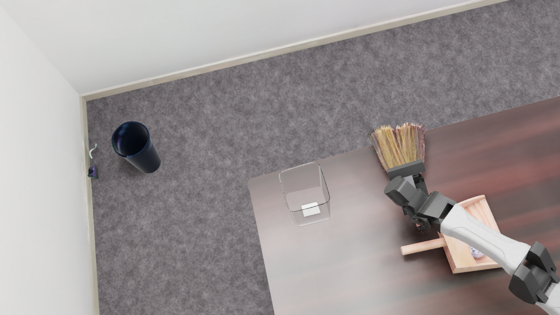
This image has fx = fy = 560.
[request] Please tell me the depth of the clear bin seen at (x=300, y=187) as seen from the camera. [feet] Roughly is fine.
[reply] Approximately 5 feet
[request] What margin of depth does pixel (x=150, y=198) have over pixel (x=556, y=283) (feet)? Roughly is fine.
[reply] Approximately 4 feet
[request] Could you work out the distance between the broom seen at (x=400, y=152) and the clear bin seen at (x=300, y=187) (feet)? Roughly is fine.
[reply] Approximately 1 foot
[request] How far is the broom seen at (x=400, y=152) from where the picture was taken (feet)? Roughly is fine.
[reply] Approximately 5 feet
[request] I'm trying to tell which is farther from the camera, pixel (x=544, y=149) or pixel (x=545, y=60).
[reply] Pixel (x=545, y=60)
